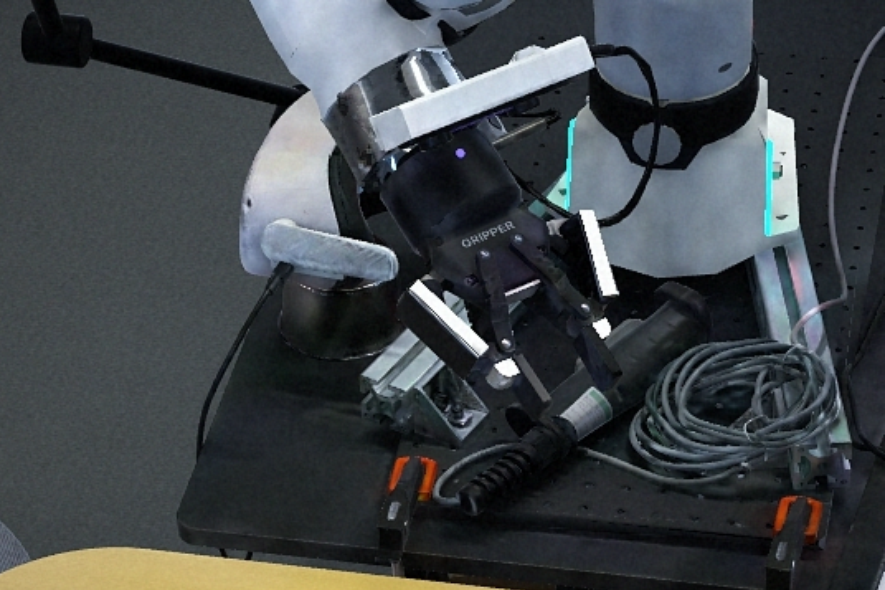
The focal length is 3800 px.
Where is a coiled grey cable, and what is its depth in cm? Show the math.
Pixel: (803, 364)
Opposite edges: (642, 406), (840, 406)
Apparent size = 840 - 642 = 198 px
Real size ~ 13.9 cm
Depth = focal length * real size / apparent size = 3800 * 13.9 / 198 = 266.8 cm
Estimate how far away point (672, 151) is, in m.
2.663
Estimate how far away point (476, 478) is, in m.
2.571
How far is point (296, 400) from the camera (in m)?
2.710
